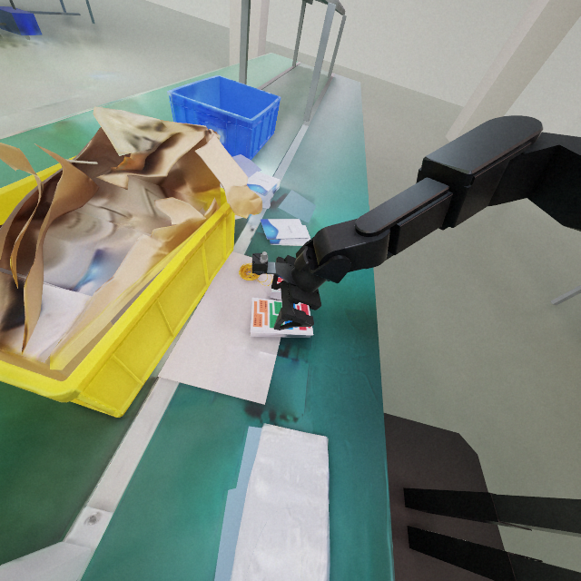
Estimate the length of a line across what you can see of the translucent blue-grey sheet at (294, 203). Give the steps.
Real span ≈ 12.2 cm
Opposite edges: (285, 198), (312, 214)
Span in pixels = sqrt((312 - 285)^2 + (214 - 198)^2) = 31 px
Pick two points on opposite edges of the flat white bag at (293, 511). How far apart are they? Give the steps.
Real span ≈ 11.6 cm
Opposite edges: (246, 503), (324, 517)
Span in pixels = sqrt((324 - 246)^2 + (517 - 503)^2) = 79 px
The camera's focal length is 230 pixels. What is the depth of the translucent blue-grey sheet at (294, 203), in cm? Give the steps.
Depth = focal length * real span / span in pixels = 230 * 12.2 / 31 = 90.5 cm
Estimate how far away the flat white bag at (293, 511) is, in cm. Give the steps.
Depth = focal length * real span / span in pixels = 230 * 11.6 / 79 = 33.8 cm
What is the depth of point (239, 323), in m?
0.517
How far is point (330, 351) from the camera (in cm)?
52.6
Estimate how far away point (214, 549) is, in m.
0.307
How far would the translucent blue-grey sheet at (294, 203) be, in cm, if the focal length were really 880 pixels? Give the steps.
Depth = focal length * real span / span in pixels = 880 * 12.2 / 31 = 346.3 cm
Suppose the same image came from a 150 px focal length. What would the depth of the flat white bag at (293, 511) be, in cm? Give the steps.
Depth = focal length * real span / span in pixels = 150 * 11.6 / 79 = 22.0 cm
